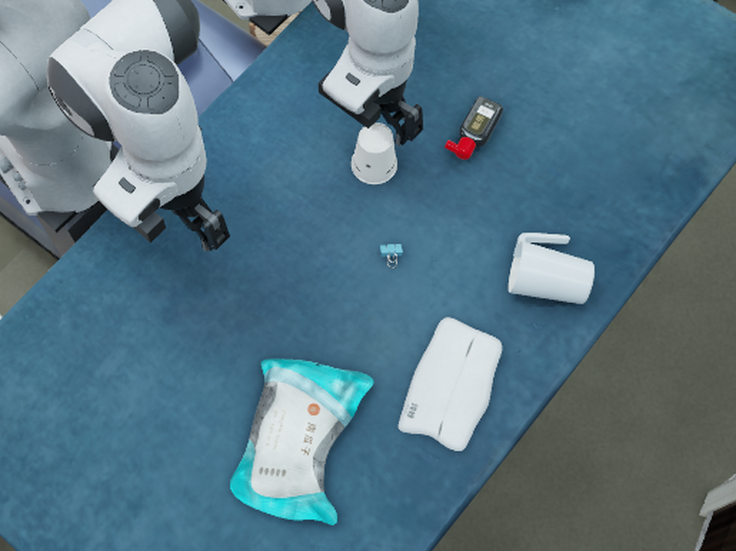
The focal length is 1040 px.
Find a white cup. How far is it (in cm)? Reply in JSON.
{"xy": [526, 273], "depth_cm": 151.5}
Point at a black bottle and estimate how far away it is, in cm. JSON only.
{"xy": [488, 116], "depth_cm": 166.9}
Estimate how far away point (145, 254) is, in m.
1.650
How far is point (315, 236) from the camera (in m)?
1.641
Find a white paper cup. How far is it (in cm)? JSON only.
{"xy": [379, 147], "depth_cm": 160.1}
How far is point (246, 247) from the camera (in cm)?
164.2
